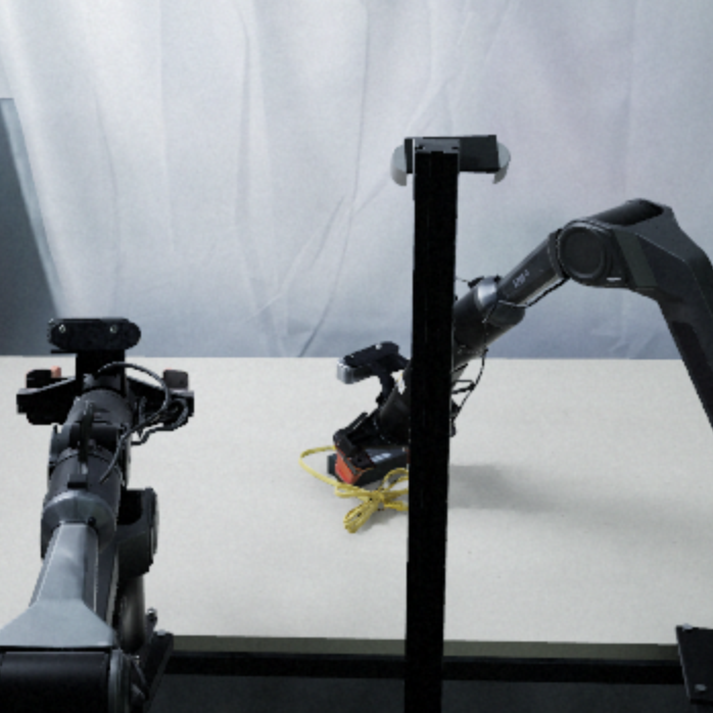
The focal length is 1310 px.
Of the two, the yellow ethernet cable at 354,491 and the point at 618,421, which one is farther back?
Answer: the point at 618,421
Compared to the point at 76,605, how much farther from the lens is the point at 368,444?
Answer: 58 centimeters
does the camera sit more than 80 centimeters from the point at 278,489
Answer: yes
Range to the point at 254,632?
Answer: 128 centimeters
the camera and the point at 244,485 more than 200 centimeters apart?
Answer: no
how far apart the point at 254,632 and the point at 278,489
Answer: 29 centimeters
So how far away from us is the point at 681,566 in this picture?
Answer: 141 centimeters
